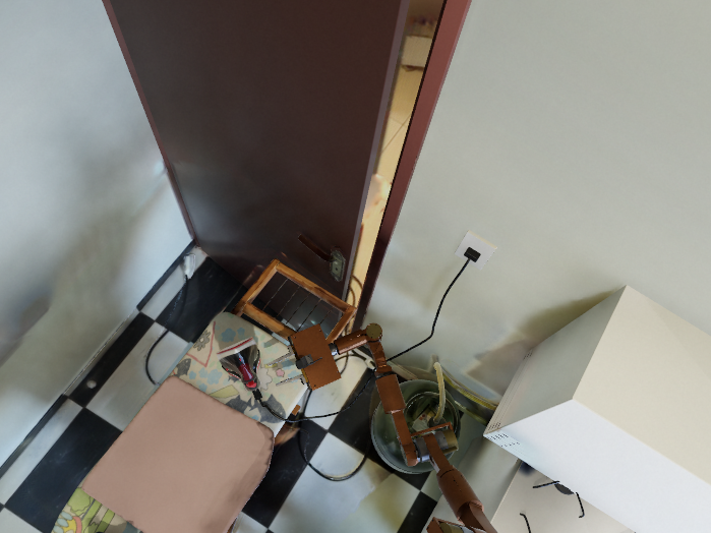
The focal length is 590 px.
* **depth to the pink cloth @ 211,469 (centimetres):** 152
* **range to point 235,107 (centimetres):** 133
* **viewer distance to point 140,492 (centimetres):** 148
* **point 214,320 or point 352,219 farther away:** point 214,320
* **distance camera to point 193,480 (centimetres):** 150
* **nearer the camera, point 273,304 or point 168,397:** point 168,397
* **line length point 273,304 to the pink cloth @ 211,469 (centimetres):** 99
